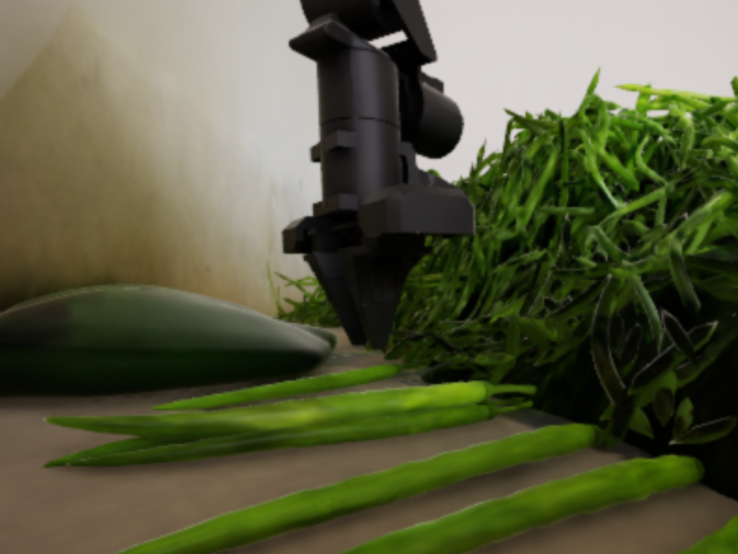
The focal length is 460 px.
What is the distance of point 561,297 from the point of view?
0.430 meters

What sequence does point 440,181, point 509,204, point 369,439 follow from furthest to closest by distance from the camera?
point 509,204 > point 440,181 > point 369,439

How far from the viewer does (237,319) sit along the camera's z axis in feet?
1.781

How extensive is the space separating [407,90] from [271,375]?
29.2 cm

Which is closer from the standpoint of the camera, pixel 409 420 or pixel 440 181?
pixel 409 420

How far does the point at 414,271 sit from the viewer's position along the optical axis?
74.1 cm

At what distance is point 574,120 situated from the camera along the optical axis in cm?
51.0

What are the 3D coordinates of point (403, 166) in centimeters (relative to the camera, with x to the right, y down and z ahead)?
(3.0, -8.0, 33.1)

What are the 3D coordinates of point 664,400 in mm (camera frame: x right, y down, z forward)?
(170, 71, 230)

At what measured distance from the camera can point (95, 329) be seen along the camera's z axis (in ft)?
1.409

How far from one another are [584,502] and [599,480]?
0.014m

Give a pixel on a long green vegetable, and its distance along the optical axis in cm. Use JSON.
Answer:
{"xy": [215, 401], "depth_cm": 36.9}

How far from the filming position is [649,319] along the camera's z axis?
28.0 cm

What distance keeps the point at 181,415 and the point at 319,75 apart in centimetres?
22.8

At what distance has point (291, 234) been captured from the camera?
1.255ft

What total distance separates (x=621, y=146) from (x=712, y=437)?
41.7 centimetres

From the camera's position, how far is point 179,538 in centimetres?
16.1

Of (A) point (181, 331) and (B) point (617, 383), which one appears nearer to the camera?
(B) point (617, 383)
